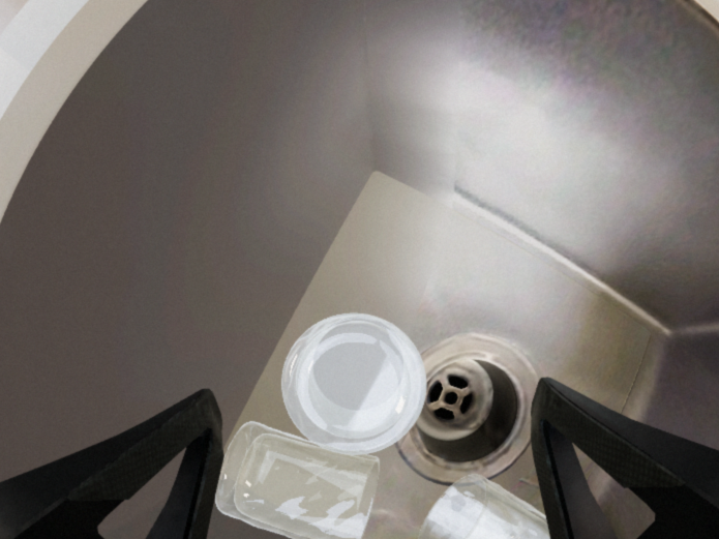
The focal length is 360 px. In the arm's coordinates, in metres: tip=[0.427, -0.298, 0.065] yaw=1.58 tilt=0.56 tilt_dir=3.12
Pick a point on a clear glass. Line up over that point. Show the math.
Clear glass: at (306, 486)
Going straight down, the gripper lands at: (371, 379)
Error right in the picture ≈ -0.037 m
Error up in the picture ≈ -0.066 m
Picture right, in the arm's axes = (cos(yaw), sin(yaw)) = (cos(1.58), sin(1.58)) = (-0.009, 1.000)
Picture up, in the arm's axes = (-sin(yaw), cos(yaw)) = (-1.000, -0.009)
Move = error right · picture right + error up · picture up = -0.037 · (-0.009, 1.000) + (-0.066) · (-1.000, -0.009) = (0.066, -0.036) m
Target = tip + move = (0.427, -0.298) + (0.066, -0.036) = (0.493, -0.334) m
Length of the move = √(0.066² + (-0.036)²) = 0.075 m
Lined up before moving (within 0.02 m)? 0.075 ≥ 0.02, so no
